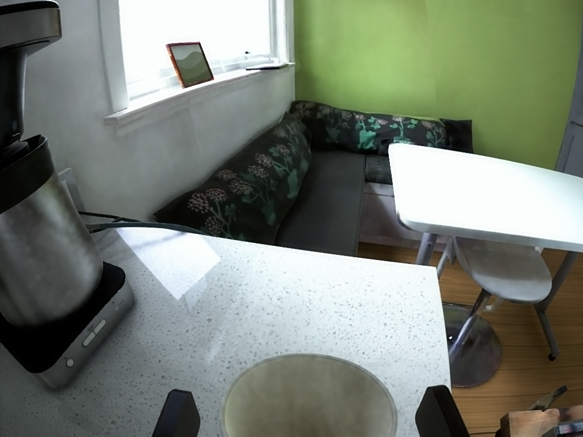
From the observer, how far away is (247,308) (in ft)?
1.08

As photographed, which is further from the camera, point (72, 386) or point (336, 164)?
point (336, 164)

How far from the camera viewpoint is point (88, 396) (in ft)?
0.71

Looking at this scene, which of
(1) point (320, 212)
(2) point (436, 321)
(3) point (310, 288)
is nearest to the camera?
(2) point (436, 321)

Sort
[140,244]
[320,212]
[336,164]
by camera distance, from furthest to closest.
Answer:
[336,164] → [320,212] → [140,244]

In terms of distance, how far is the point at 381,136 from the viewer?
5.784 feet

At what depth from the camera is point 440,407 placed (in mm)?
78

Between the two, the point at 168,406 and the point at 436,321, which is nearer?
the point at 168,406

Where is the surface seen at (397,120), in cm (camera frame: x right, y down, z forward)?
(67.7, -62.6, 178.1)

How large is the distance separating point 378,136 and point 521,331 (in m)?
1.42

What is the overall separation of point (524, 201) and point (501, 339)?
76.6cm

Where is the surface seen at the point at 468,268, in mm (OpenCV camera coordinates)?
(589, 165, 878)

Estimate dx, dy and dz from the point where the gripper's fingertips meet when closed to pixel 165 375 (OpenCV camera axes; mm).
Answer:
(-127, 89, 148)

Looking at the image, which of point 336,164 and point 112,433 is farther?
point 336,164

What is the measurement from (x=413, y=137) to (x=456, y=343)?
121.4 cm

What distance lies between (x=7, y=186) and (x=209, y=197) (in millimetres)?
674

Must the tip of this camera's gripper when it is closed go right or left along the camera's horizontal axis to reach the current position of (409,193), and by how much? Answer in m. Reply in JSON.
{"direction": "right", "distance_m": 0.381}

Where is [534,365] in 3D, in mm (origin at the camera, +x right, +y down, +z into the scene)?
(1196, 721, 1023)

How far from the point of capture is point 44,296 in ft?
0.71

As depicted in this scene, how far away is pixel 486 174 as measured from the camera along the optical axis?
1.10 metres

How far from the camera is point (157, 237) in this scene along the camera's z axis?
449 mm

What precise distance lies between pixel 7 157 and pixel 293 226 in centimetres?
102.5

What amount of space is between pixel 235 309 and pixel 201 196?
0.57 m

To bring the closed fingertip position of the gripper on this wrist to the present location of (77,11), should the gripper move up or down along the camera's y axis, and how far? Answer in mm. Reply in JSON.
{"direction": "up", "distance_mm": 467}

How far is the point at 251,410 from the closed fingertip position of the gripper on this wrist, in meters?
0.08

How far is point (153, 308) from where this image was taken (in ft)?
1.06

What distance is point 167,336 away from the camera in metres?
0.29
